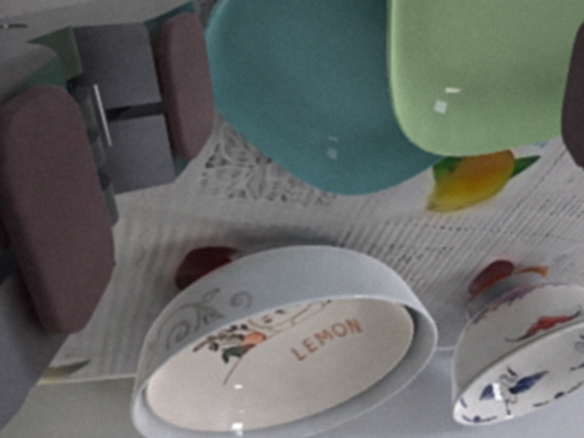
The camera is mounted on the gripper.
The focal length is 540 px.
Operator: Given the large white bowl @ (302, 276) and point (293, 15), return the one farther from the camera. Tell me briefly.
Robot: The large white bowl @ (302, 276) is further away.
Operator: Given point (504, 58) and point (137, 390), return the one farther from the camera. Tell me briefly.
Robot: Point (137, 390) is further away.
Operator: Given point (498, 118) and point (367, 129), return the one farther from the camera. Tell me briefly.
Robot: Point (367, 129) is further away.
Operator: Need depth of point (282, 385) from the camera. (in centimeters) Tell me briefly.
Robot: Point (282, 385) sits about 44.4 centimeters away.
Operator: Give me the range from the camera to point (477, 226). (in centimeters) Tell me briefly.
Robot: Approximately 40.0 centimeters.
